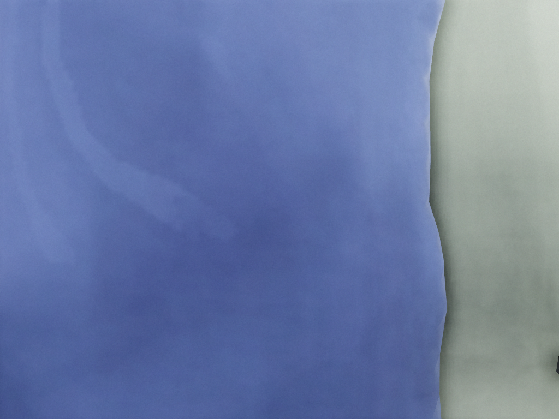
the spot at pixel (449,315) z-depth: 81 mm
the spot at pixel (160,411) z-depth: 53 mm
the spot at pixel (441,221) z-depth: 82 mm
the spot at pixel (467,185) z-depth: 82 mm
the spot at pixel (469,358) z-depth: 80 mm
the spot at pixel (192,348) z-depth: 53 mm
